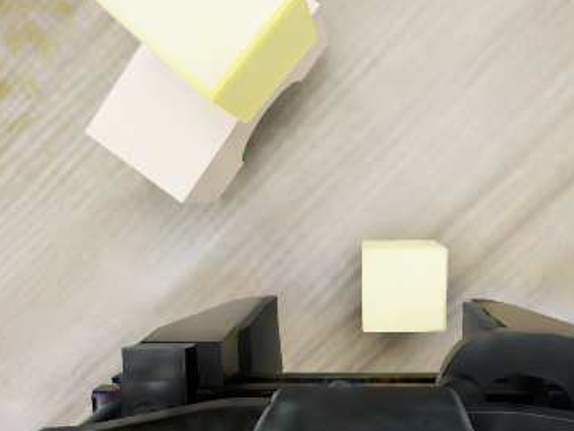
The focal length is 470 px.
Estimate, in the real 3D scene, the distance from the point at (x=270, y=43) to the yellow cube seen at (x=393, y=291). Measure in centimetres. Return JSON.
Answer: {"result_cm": 8.7}
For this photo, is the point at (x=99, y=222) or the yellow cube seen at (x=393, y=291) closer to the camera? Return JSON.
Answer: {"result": "yellow cube seen at (x=393, y=291)"}
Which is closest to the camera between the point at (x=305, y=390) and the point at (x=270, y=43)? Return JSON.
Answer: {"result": "point at (x=305, y=390)"}
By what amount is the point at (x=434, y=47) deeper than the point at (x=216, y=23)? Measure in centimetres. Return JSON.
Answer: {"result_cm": 7.9}
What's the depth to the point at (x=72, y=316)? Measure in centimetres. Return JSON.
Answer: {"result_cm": 20.7}
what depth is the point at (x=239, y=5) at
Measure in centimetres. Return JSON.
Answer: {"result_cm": 9.8}
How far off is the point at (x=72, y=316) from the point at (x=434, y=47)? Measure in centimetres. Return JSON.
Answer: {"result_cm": 17.8}
